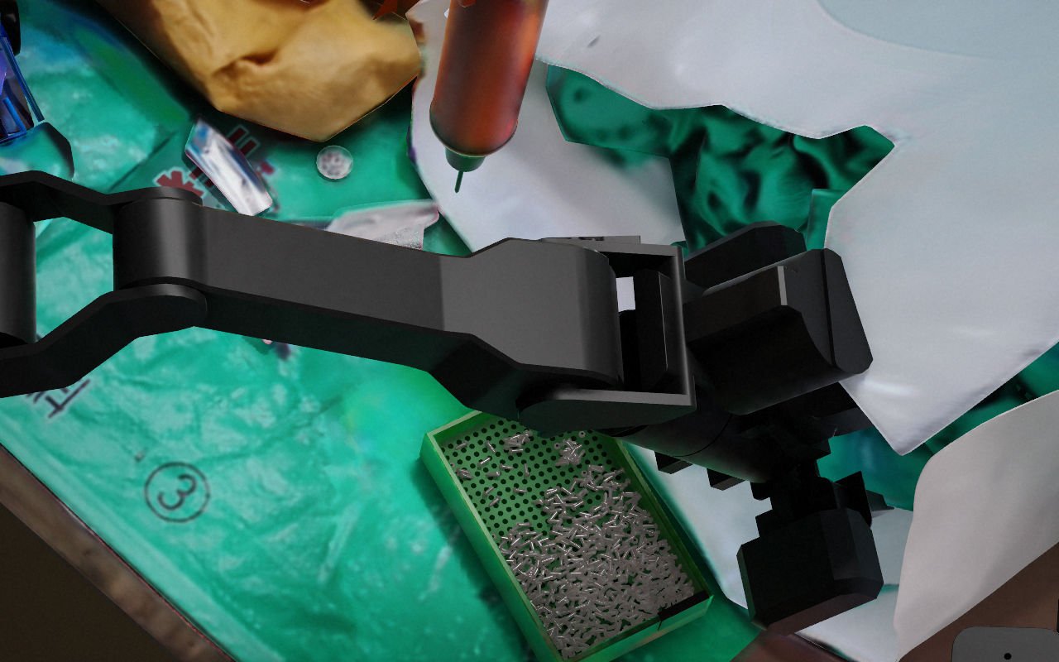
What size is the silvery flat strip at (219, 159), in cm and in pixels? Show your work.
Physical size ≈ 5.6 cm
Edges: (192, 129), (264, 209)
Apparent size = √((264 − 192)² + (209 − 129)²) = 108 px
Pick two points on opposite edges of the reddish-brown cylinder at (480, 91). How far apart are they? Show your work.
Physical size ≈ 4.0 cm
Edges: (436, 80), (521, 101)
Apparent size = √((521 − 436)² + (101 − 80)²) = 88 px
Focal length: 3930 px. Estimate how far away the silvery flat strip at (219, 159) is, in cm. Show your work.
Depth = focal length × physical size / apparent size = 3930 × 5.6 / 108 = 203.8 cm
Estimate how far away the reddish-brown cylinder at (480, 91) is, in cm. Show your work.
Depth = focal length × physical size / apparent size = 3930 × 4.0 / 88 = 178.6 cm
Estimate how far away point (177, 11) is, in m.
1.915
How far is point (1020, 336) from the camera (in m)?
1.699
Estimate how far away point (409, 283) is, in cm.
162.9
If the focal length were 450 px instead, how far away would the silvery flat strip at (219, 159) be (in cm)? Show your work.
Depth = focal length × physical size / apparent size = 450 × 5.6 / 108 = 23.3 cm
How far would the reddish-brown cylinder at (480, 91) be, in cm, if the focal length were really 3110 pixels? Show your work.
Depth = focal length × physical size / apparent size = 3110 × 4.0 / 88 = 141.4 cm
